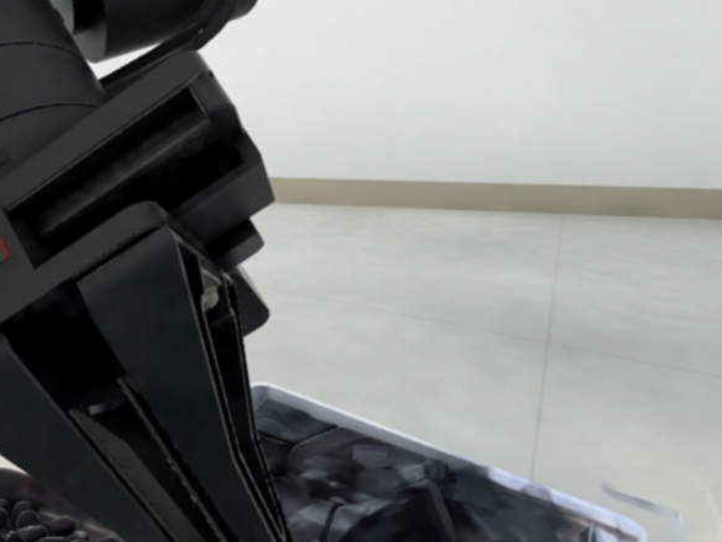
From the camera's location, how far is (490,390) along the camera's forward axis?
2.446 ft

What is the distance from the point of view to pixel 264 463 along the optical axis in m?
0.128

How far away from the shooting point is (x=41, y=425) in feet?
0.279

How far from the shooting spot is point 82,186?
94 mm

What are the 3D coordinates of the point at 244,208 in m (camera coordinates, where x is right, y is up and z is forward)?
(-0.030, 0.015, 0.129)

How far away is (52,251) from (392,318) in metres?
0.858

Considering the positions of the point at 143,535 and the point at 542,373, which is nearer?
the point at 143,535

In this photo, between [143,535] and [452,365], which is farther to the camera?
[452,365]

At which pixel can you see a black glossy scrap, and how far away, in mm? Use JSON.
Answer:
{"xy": [485, 514], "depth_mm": 454}

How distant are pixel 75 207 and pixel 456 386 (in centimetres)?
68.9

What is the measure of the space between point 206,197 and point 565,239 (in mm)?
1586

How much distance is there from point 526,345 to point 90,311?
863mm

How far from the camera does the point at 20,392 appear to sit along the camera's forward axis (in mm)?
83

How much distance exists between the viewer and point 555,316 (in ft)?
3.386

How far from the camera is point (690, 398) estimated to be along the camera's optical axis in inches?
31.21

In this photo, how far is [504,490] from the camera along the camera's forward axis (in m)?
0.478

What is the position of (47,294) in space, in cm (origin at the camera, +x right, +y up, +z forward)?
(-5.7, -0.4, 8.5)
